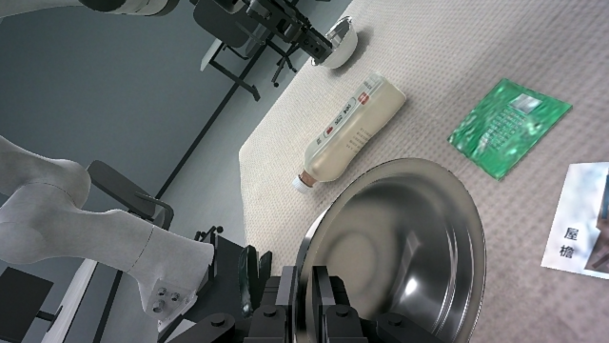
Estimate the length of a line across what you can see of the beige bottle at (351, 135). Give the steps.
Physical size: about 6.1 cm
Opposite edges: (333, 120), (363, 146)
Size in the image = sqrt((363 - 333)^2 + (146 - 120)^2) = 40 px
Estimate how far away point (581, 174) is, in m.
0.294
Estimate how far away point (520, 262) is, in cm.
29.9
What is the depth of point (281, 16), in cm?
41.5
